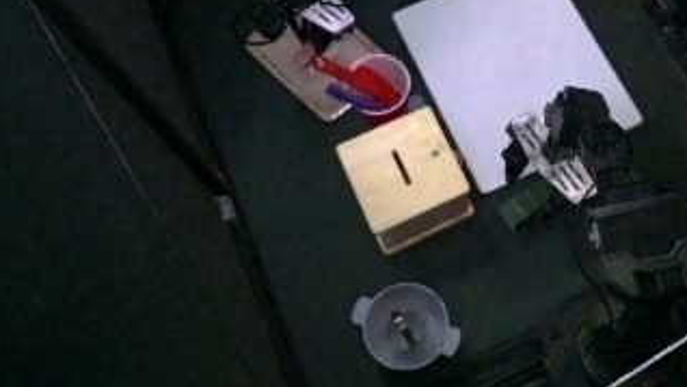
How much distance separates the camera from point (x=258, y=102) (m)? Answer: 1.48
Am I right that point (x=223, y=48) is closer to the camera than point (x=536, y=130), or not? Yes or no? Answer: no
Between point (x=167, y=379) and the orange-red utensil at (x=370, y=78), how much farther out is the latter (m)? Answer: 0.56
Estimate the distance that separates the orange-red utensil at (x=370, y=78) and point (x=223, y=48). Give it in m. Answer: 0.30
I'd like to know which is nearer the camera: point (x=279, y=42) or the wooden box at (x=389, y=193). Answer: wooden box at (x=389, y=193)
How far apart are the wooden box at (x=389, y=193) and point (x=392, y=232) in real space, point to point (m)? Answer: 0.06
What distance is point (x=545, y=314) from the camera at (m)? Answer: 1.26
